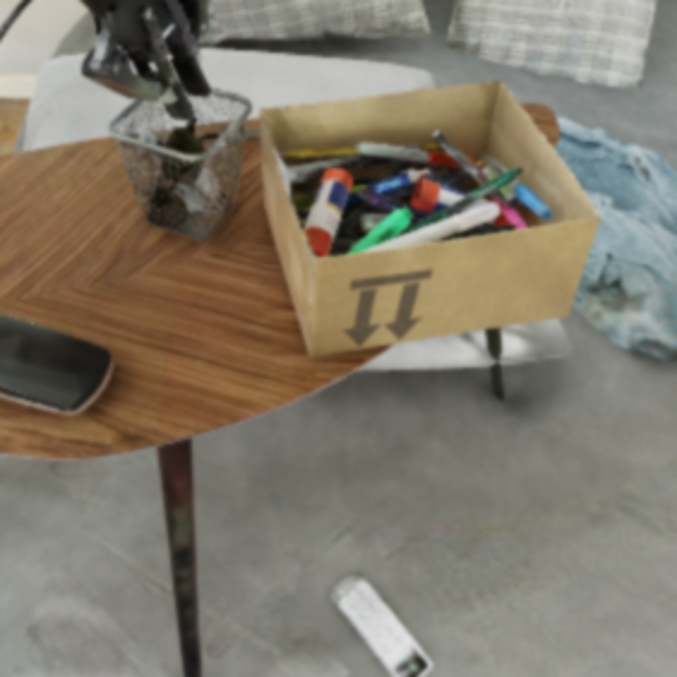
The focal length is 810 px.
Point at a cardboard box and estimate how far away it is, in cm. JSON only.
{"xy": [507, 260], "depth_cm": 62.7}
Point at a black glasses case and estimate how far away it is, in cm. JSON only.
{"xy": [10, 358], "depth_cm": 62.0}
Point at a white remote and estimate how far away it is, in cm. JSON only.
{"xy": [406, 651], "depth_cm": 94.2}
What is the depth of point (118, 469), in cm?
111.1
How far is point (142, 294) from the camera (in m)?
0.708
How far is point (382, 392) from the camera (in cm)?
121.3
